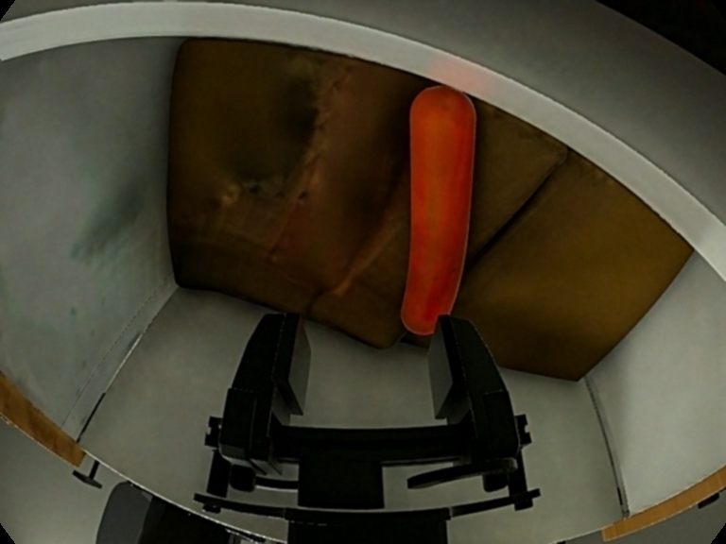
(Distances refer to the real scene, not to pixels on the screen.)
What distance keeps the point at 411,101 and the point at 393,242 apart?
0.064 meters

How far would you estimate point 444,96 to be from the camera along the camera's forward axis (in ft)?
0.284

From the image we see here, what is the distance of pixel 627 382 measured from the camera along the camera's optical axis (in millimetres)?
152

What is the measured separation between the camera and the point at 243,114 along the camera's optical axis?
0.108m

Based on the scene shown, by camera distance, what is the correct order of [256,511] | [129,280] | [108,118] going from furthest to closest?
[129,280] > [108,118] > [256,511]

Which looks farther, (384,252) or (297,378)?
(384,252)

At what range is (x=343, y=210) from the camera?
13.5 centimetres

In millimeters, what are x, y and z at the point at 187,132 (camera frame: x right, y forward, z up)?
(-80, 113, 64)

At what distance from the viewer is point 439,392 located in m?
0.096

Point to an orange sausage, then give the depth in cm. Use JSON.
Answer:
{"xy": [435, 250], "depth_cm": 11.7}

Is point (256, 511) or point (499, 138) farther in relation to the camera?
point (499, 138)

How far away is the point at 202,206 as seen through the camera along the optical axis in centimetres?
13.6

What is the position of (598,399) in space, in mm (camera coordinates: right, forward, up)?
(196, 183, -106)

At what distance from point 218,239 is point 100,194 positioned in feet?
0.239

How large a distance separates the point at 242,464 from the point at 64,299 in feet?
0.298

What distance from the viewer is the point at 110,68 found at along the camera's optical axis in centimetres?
6.2

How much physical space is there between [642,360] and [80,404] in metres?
0.332

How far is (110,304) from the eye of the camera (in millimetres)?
106
